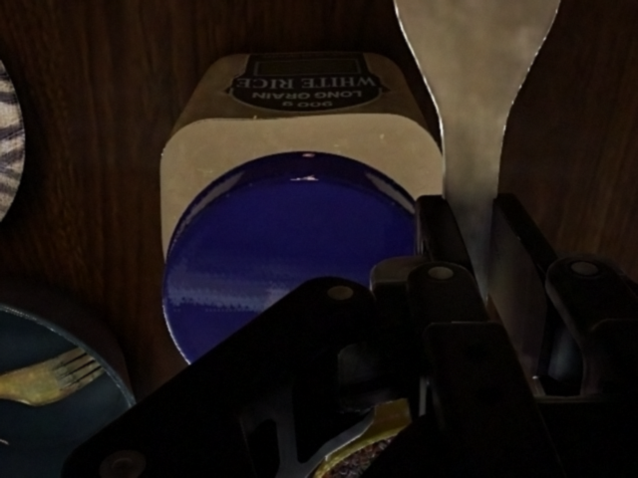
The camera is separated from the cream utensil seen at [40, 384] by 0.39 m.
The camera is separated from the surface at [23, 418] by 0.44 m.
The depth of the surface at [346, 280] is 0.12 m.
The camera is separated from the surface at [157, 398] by 0.09 m.
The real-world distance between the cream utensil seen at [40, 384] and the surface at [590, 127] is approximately 0.33 m.
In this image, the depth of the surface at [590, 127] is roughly 0.36 m.
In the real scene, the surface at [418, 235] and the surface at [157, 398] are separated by 0.08 m, point to point.
